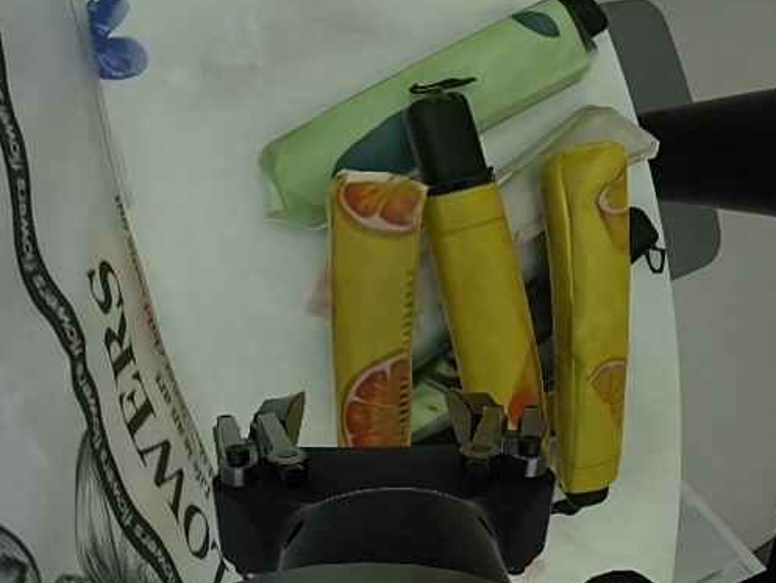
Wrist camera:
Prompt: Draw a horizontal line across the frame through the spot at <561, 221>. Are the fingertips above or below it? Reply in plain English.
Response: The fingertips appear below the spot at <561, 221> in the frame.

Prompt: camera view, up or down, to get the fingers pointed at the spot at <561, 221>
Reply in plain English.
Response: Go up.

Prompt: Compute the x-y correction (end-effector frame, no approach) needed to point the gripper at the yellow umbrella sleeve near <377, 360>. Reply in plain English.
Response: 0.1 cm right and 1.2 cm up to line up with the yellow umbrella sleeve near <377, 360>.

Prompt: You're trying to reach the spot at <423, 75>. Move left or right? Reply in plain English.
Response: My answer: right.

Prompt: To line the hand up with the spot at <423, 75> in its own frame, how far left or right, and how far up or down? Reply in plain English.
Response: The in-plane displacement from the gripper axis to the spot at <423, 75> amounts to 3.2 cm right and 17.9 cm up.

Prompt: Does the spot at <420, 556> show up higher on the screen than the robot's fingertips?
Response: No.

